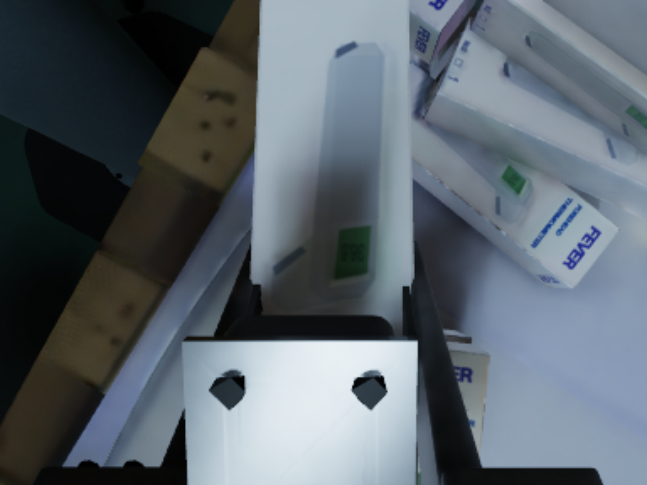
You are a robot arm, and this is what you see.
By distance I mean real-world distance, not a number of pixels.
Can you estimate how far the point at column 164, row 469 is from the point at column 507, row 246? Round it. Approximately 11 in
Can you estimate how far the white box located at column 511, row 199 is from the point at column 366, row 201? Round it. Approximately 7 in
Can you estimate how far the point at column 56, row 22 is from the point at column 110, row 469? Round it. Approximately 22 in
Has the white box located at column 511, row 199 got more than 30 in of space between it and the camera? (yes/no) No
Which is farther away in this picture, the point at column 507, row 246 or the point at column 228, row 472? The point at column 507, row 246
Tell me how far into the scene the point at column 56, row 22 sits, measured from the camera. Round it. Approximately 22 in
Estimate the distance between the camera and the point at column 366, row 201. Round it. Approximately 6 in
